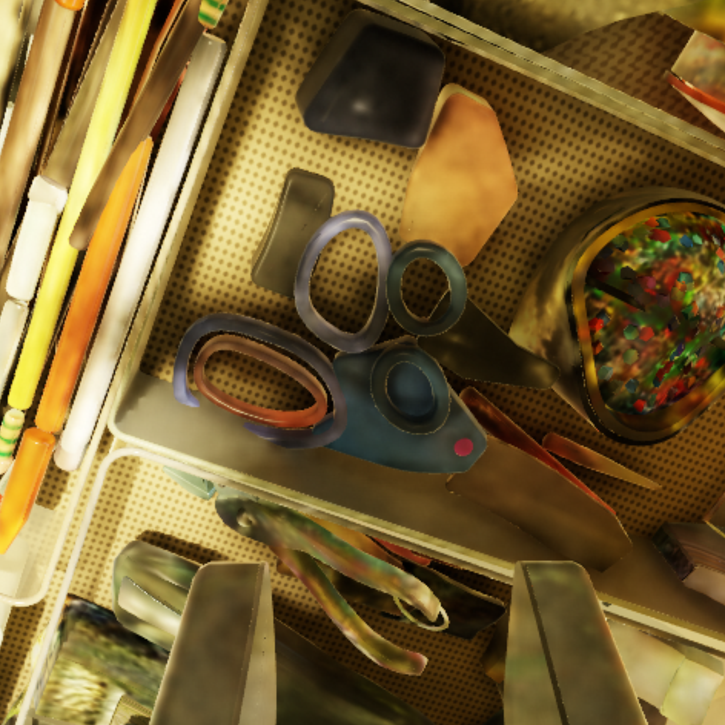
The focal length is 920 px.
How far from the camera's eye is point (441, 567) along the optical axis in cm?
37.6

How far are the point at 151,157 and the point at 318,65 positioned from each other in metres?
0.063

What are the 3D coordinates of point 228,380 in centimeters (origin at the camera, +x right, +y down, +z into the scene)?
(-4.9, 0.6, 33.4)

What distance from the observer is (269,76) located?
0.292 metres

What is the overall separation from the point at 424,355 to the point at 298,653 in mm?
121

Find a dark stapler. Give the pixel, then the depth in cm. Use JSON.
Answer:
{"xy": [329, 696], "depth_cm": 34.2}

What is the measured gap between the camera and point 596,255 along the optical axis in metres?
0.290

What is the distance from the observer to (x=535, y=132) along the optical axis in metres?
0.306

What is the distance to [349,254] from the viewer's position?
1.044ft

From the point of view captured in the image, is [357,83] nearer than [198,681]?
No

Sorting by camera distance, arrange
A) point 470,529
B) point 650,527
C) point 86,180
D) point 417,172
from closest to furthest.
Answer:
point 86,180 → point 417,172 → point 470,529 → point 650,527

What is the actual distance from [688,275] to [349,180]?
0.371 feet

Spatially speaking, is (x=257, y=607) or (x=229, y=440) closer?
(x=257, y=607)

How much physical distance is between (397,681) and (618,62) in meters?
0.264

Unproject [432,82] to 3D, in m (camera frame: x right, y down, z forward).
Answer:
(0.021, -0.083, 0.273)

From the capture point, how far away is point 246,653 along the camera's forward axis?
78 mm

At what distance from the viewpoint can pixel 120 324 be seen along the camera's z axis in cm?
28.7

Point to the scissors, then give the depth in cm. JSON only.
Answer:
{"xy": [498, 467], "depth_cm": 33.0}

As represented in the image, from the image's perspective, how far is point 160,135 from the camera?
0.975ft
